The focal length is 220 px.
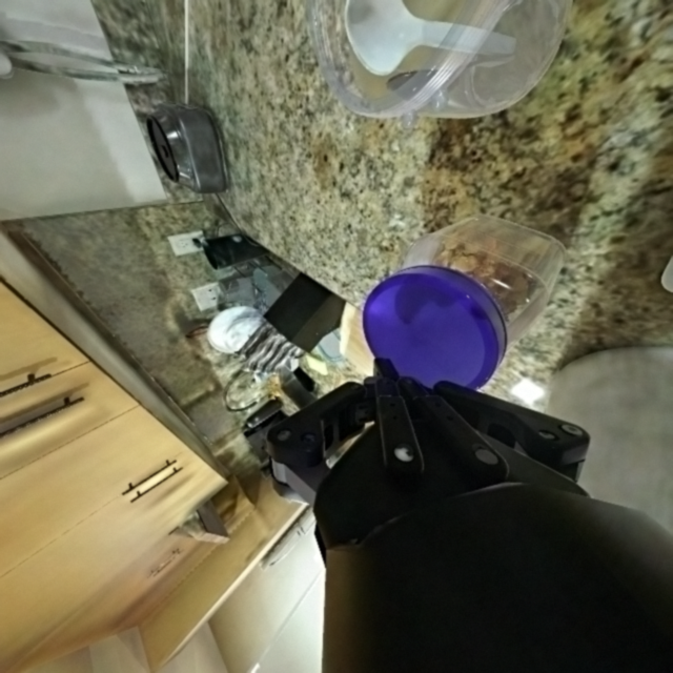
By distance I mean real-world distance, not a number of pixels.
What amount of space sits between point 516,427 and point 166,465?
1.228 metres

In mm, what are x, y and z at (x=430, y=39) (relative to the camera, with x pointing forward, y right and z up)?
(139, 61, 191)

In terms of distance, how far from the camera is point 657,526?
0.035 m

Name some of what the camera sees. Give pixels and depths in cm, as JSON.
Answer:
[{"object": "knife block", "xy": [308, 320], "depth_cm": 53.8}, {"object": "dark grey appliance", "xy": [191, 136], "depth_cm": 48.2}]

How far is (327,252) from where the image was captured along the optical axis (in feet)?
1.469

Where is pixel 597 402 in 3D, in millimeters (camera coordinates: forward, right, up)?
(179, 216, -54)

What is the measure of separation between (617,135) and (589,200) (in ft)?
0.141

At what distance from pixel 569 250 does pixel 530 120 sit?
12.4 cm

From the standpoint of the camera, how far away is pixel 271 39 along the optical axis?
323mm

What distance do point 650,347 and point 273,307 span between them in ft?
1.984

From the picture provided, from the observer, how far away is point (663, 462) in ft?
0.417

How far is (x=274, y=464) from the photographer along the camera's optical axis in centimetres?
8.3

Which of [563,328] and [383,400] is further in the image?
[563,328]

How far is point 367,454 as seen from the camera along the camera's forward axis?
3.07 inches

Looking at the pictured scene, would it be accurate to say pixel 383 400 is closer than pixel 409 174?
Yes

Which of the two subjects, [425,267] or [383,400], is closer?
[383,400]

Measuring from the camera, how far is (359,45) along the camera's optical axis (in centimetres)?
12.7

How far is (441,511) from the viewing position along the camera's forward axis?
3.7cm
